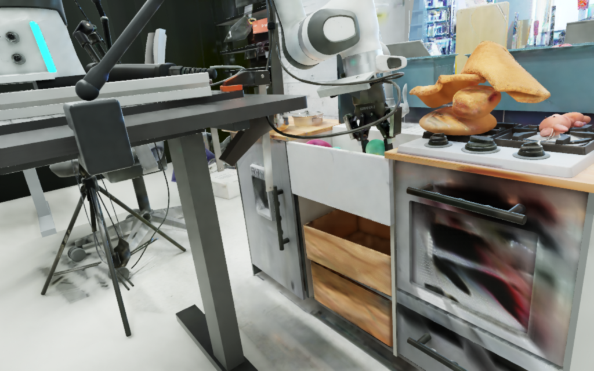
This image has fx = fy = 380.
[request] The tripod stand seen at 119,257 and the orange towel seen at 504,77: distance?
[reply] about 137.4 cm
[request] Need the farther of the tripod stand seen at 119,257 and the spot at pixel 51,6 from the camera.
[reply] the tripod stand seen at 119,257
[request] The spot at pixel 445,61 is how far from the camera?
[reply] about 90.1 cm
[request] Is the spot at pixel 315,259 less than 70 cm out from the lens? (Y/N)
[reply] N
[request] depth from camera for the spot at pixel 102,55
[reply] about 99.0 cm
